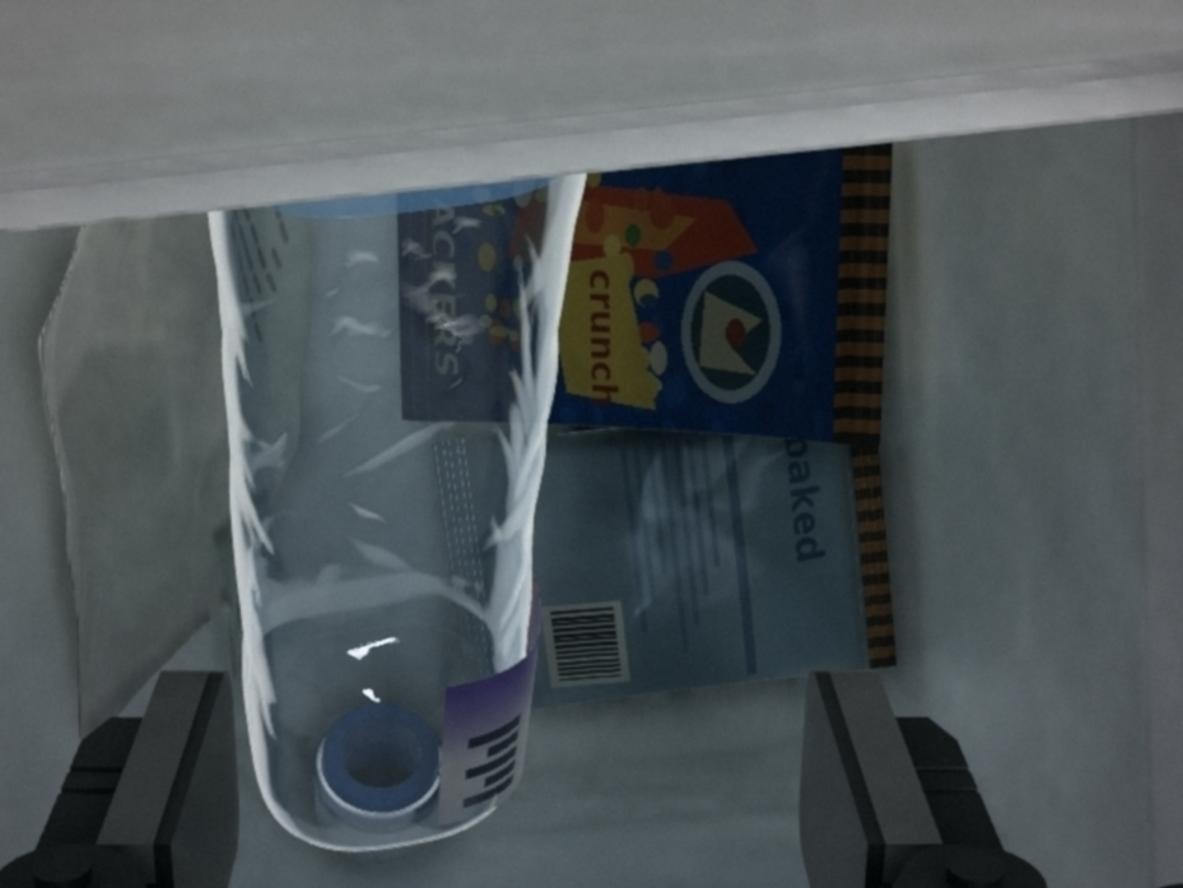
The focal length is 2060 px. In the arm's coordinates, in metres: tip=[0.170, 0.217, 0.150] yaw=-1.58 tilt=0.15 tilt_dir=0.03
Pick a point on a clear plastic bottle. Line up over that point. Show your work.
Clear plastic bottle: pixel (343, 412)
Spot straight below the gripper: (523, 469)
Offset right in the image ≈ -0.028 m
Offset up in the image ≈ 0.015 m
Image right, in the arm's axes = (cos(yaw), sin(yaw)) = (cos(-1.58), sin(-1.58)) = (-0.009, -1.000)
Image up, in the arm's axes = (-sin(yaw), cos(yaw)) = (1.000, -0.009)
Move = offset right * image right + offset up * image up = -0.028 * (-0.009, -1.000) + 0.015 * (1.000, -0.009) = (0.015, 0.028) m
New position = tip + move = (0.170, 0.217) + (0.015, 0.028) = (0.185, 0.245) m
Length of the move = sqrt(0.015^2 + 0.028^2) = 0.032 m
Lined up to begin with (within 0.02 m)? 0.032 >= 0.02, so no
